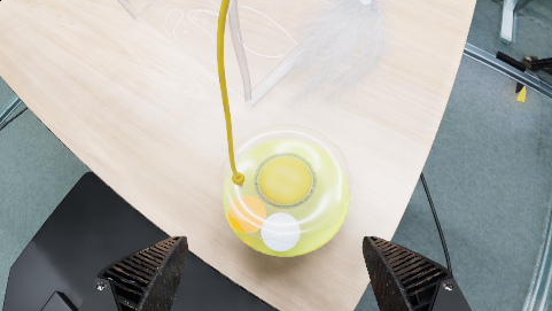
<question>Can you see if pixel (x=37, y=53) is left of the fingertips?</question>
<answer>yes</answer>
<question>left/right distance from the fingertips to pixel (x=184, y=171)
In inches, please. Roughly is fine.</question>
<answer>left: 3</answer>
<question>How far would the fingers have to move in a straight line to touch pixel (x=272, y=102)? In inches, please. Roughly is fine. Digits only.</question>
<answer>6</answer>
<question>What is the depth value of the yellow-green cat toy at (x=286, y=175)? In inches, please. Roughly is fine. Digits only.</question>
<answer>8</answer>
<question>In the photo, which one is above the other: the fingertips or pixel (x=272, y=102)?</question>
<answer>pixel (x=272, y=102)</answer>
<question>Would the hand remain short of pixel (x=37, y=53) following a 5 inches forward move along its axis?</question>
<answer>yes</answer>
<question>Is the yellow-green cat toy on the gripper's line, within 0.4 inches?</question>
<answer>no</answer>
